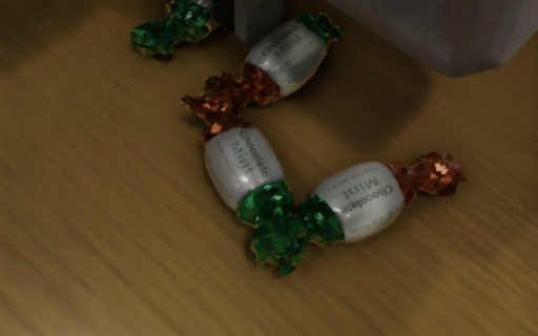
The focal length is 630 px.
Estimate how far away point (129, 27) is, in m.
0.21
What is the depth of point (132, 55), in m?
0.21
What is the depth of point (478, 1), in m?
0.11
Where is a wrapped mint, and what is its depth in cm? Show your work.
Pixel: (284, 74)
Edges: (259, 40), (303, 83)
Span in pixels = sqrt((303 - 259)^2 + (83 - 40)^2) = 62 px
Physical span: about 1.9 cm
Distance from the camera = focal length * physical span / span in pixels = 630 * 1.9 / 62 = 19.3 cm
